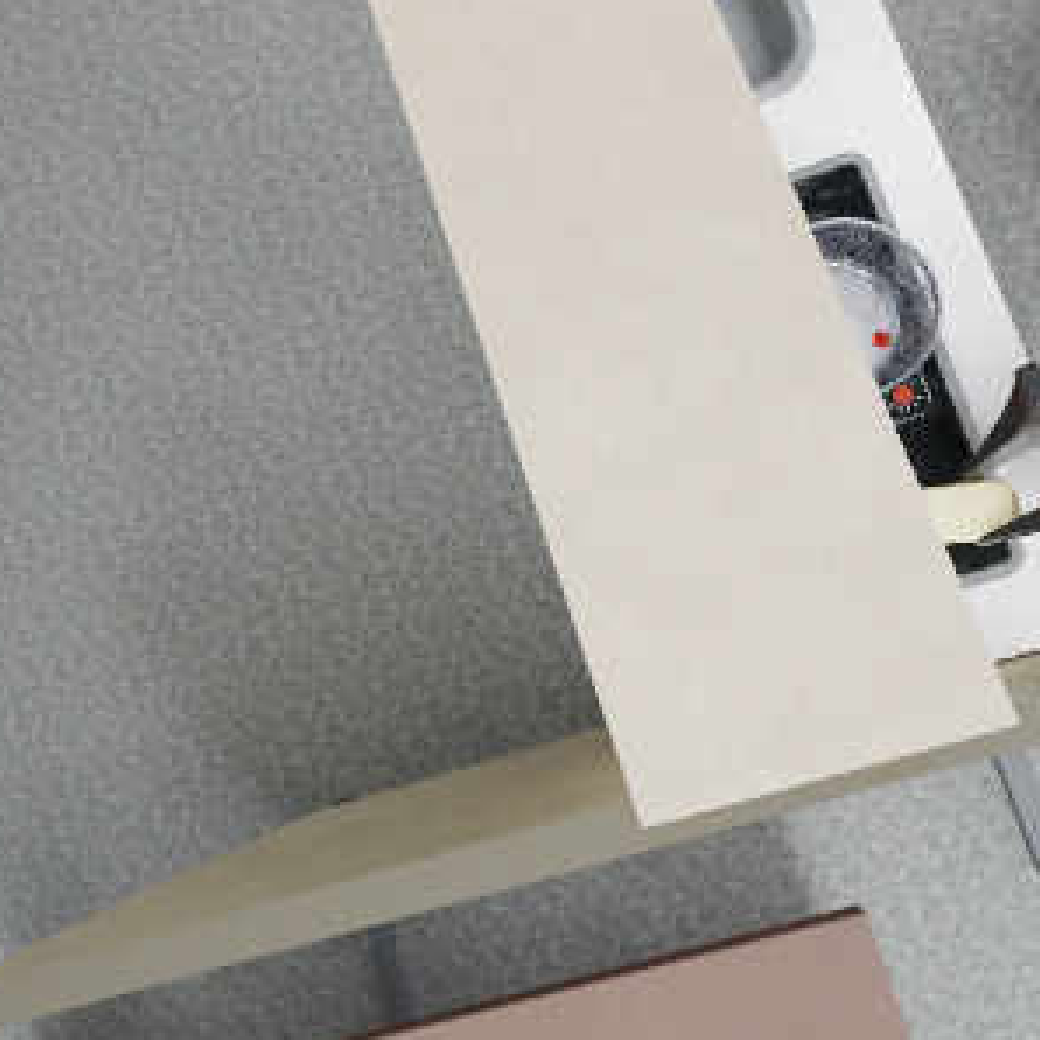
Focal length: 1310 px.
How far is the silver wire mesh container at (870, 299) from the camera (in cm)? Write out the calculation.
Physical size ~ 9.4 cm
Opposite edges: (858, 217), (920, 364)
Size in the image = sqrt((920 - 858)**2 + (364 - 217)**2) = 160 px
Depth = focal length * physical size / size in the image = 1310 * 9.4 / 160 = 77.0 cm
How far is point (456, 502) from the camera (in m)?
1.551
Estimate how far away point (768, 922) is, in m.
1.420
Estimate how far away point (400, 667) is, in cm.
154.3
